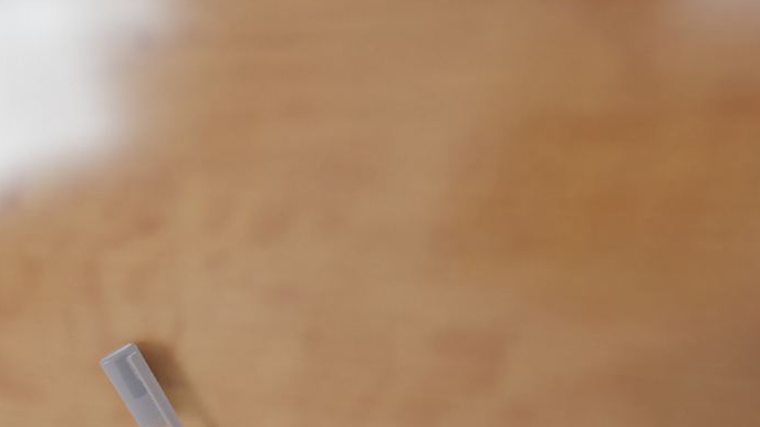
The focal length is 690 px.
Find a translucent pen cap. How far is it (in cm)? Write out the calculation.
Location: (129, 366)
Edges: (132, 415), (165, 395)
Size in pixels = sqrt((165 - 132)^2 + (415 - 395)^2) = 39 px
Real size ≈ 1.0 cm
Distance = focal length * real size / size in pixels = 690 * 1.0 / 39 = 17.7 cm
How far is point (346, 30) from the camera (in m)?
0.134
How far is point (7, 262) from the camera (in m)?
0.196
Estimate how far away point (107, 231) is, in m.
0.178
